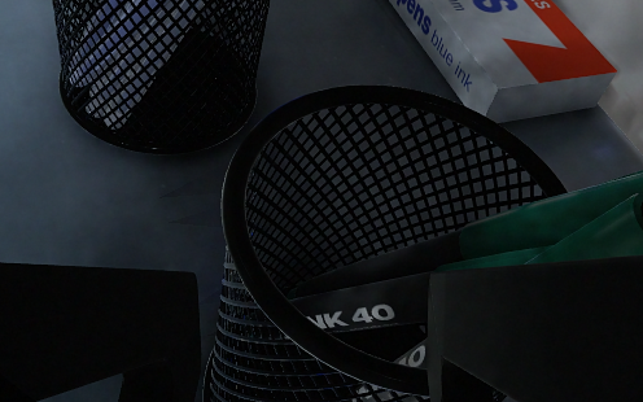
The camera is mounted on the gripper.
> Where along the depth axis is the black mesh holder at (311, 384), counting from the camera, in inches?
9.1 in
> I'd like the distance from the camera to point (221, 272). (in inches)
10.0 in
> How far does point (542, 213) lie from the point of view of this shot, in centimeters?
15.4 cm
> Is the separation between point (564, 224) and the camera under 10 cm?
no
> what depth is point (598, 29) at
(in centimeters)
44.8 cm
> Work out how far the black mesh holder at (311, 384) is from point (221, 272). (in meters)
0.054 m
